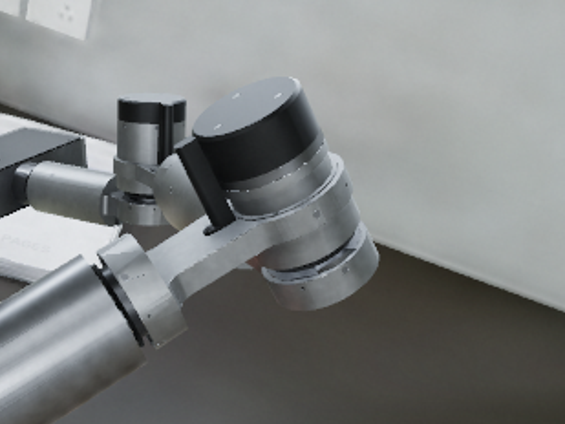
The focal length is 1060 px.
How far from the camera would you say the spot at pixel x=154, y=295 is in cm? Return JSON. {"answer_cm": 52.7}
Based on this photo, what's the distance between the spot at pixel x=125, y=159 and the spot at pixel x=154, y=295 in cm? Return JSON. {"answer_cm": 30.0}
Can you estimate how far the spot at pixel x=24, y=167 is from the spot at pixel x=187, y=265 in cm? Return JSON. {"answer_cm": 39.6}
Tell me if the spot at pixel x=125, y=159 is nearer to the camera than 40 cm. Return JSON. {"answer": false}
At what distance from the camera does the spot at pixel x=180, y=178 appear in cm? Return JSON. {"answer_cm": 71.0}
How far apart are the spot at pixel x=180, y=178 and the spot at pixel x=132, y=311 in real space, point to point in cm? Return JSON. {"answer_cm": 19.1}
Out of the spot at pixel x=24, y=167 and the spot at pixel x=132, y=311, which one is the farther away? Return JSON. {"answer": "spot at pixel x=24, y=167"}
